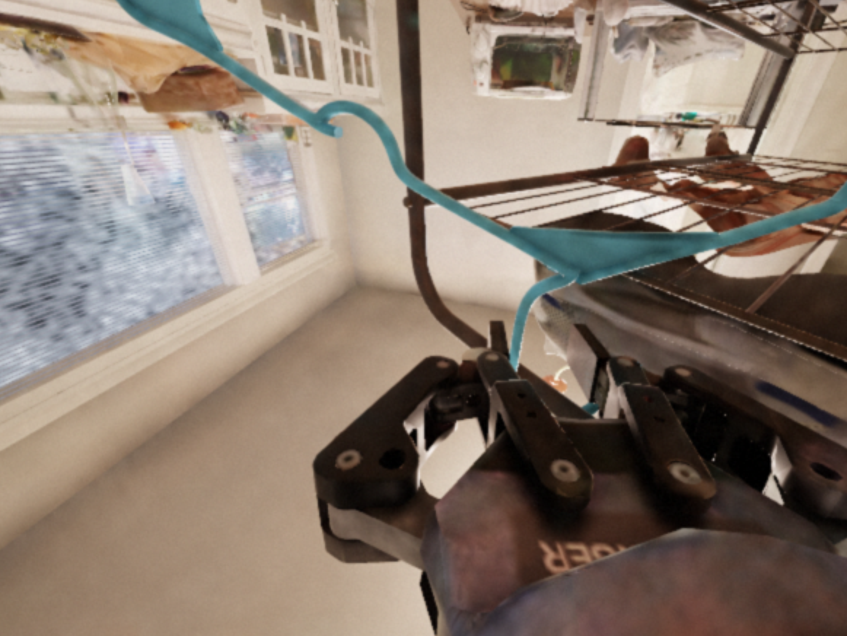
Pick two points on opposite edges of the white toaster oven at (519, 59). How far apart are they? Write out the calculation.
Physical span ≈ 34.9 cm
Endpoints: (469, 54), (578, 66)
Span in the image = √((578 - 469)² + (66 - 54)²) = 110 px
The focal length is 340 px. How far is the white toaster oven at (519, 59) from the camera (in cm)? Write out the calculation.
Distance from the camera = focal length · physical span / span in the image = 340 · 34.9 / 110 = 107.9 cm
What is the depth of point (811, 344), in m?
0.114
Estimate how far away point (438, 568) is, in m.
0.060
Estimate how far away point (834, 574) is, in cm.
3.5
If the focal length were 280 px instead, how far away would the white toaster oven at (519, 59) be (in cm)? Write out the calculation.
Distance from the camera = focal length · physical span / span in the image = 280 · 34.9 / 110 = 88.8 cm
